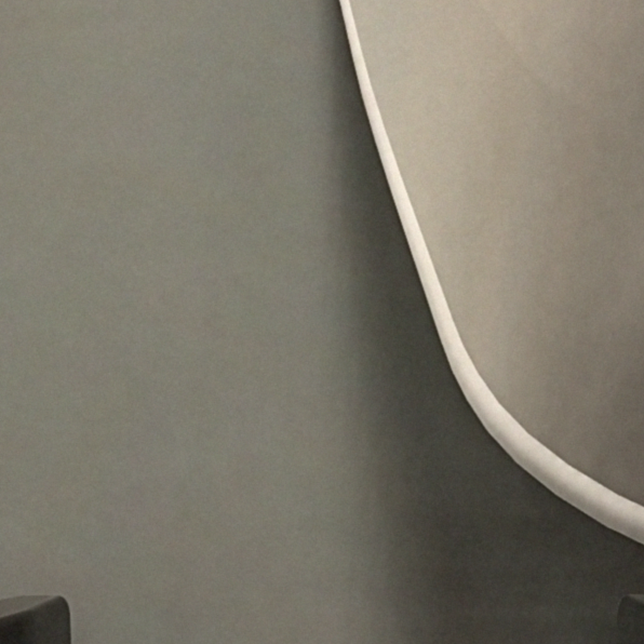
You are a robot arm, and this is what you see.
(1) What's the camera's distance to the spot at pixel <263, 217> in centimetres?
Solution: 23.7
(2) Pick the nearer of the spot at pixel <483, 238> and the spot at pixel <91, 164>.
Solution: spot at pixel <483, 238>
(3) Give the 3D distance separating the spot at pixel <263, 217> and the spot at pixel <264, 494>. Give it in centimetres.
Solution: 6.8
(4) in the picture how much farther away the spot at pixel <47, 97> is than the spot at pixel <264, 494>
Give it in centimetres.
Solution: 8.2
(5) how far between the spot at pixel <91, 164> and the spot at pixel <483, 238>
Give it in centimetres.
Solution: 14.8
(6) What's the distance from my viewpoint to the spot at pixel <262, 552> in centimetres?
Solution: 17.7
